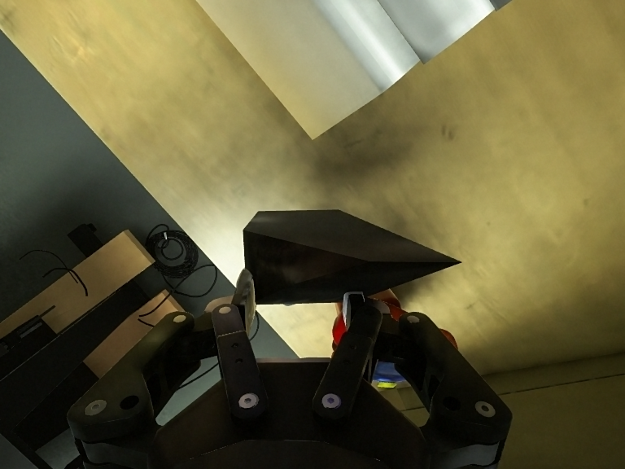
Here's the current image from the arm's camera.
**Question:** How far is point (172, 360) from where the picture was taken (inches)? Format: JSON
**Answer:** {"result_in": 6.5}

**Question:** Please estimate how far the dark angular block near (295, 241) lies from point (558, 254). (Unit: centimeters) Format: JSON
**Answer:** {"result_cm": 39.5}

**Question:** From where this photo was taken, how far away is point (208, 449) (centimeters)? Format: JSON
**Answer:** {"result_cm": 10.3}

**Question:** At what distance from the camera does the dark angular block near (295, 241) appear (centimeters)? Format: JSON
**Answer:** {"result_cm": 17.1}

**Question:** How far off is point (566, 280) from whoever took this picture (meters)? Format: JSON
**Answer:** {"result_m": 0.437}

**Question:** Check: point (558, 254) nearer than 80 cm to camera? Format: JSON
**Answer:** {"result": true}

